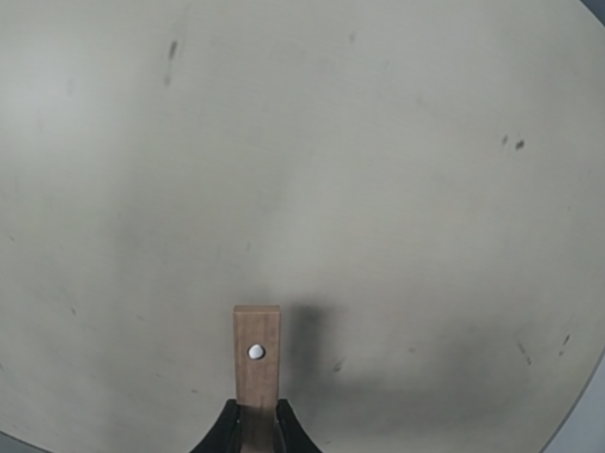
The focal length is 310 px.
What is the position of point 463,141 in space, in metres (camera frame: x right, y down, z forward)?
(0.086, -0.042, 0.143)

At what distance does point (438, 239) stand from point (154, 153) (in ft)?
0.477

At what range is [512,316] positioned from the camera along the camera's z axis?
0.169 metres

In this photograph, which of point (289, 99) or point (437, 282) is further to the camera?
point (437, 282)

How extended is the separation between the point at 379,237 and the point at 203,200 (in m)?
0.084

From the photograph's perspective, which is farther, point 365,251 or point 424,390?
point 424,390

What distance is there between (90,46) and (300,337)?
185mm

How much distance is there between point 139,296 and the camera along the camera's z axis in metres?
0.136

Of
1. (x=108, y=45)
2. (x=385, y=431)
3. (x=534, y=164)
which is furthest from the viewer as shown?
(x=385, y=431)

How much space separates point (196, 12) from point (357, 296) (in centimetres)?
16.0

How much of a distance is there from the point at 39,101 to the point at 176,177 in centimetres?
9.5

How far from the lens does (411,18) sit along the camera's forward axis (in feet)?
0.421

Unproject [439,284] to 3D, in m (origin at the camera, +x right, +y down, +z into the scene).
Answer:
(0.074, 0.032, 0.155)

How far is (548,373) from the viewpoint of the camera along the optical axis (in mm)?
192

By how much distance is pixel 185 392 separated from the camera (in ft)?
0.490

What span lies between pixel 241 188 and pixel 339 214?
4.6 cm

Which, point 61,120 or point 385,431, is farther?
point 385,431

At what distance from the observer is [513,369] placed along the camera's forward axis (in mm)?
181

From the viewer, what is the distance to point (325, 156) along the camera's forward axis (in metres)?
0.135

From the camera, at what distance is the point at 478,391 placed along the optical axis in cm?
17.8

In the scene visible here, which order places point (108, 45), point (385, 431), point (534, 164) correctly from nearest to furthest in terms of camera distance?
point (108, 45)
point (534, 164)
point (385, 431)

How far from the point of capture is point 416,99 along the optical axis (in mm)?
136

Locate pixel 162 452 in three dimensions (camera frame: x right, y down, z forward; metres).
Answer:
(-0.089, 0.160, 0.158)
